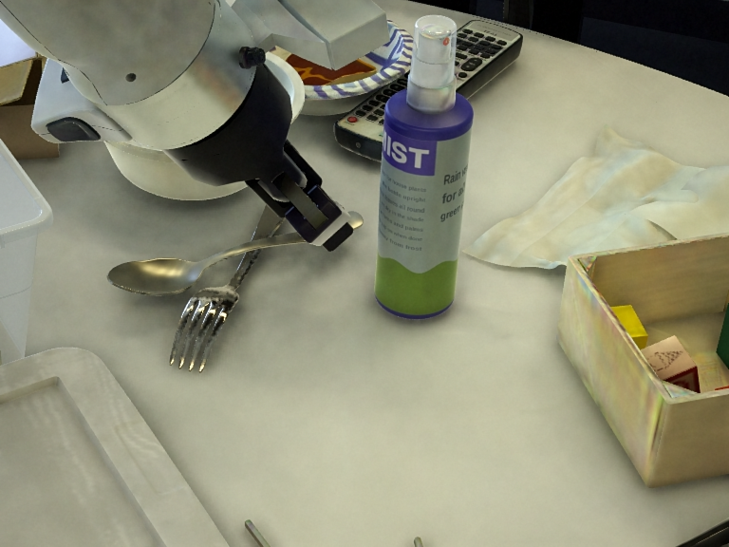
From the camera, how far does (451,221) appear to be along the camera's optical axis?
2.670ft

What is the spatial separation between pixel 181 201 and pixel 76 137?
192mm

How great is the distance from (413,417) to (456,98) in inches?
7.24

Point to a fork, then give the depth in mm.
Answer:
(222,297), 835 mm

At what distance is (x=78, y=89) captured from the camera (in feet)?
2.326

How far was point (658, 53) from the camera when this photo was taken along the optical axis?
271.4cm

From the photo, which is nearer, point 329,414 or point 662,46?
point 329,414

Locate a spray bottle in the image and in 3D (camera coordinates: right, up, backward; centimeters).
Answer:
(417, 218), at (3.1, 3.2, -80.5)

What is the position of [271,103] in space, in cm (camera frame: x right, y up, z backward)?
(-5.1, 9.3, -76.0)

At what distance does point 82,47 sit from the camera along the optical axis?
0.656 meters

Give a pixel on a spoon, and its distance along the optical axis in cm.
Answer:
(170,280), 85.7 cm

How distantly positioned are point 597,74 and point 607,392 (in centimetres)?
40.5

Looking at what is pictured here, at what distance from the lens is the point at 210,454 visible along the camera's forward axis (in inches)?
29.75

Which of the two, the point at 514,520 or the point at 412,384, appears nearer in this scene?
the point at 514,520

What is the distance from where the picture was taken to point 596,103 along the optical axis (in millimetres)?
1074

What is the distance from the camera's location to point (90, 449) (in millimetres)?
741

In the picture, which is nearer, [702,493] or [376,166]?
[702,493]

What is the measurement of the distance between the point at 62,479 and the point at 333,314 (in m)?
0.209

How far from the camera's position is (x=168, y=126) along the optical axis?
2.347 ft

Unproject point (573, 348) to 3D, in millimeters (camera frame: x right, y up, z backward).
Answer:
(124, -44, -819)
